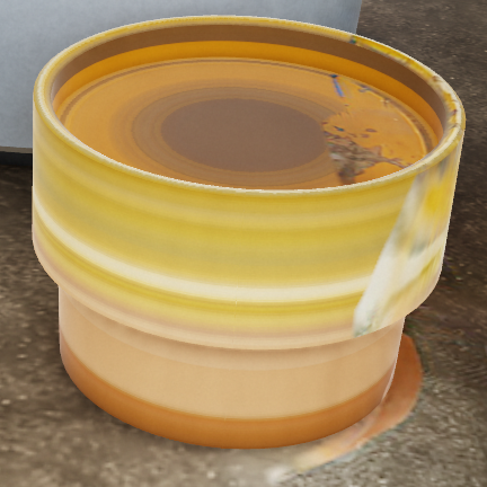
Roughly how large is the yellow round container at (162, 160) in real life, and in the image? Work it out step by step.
Actual size ≈ 27.1 cm
Edge pixels: (32, 232), (447, 232)
Apparent size = 447 − 32 = 415 px
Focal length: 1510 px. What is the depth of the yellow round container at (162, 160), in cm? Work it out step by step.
Distance = focal length × actual size / apparent size = 1510 × 27.1 / 415 = 98.6 cm
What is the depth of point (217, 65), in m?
1.130
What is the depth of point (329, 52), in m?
1.119
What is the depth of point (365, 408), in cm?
104.1
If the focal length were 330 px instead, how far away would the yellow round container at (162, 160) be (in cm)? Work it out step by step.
Distance = focal length × actual size / apparent size = 330 × 27.1 / 415 = 21.5 cm
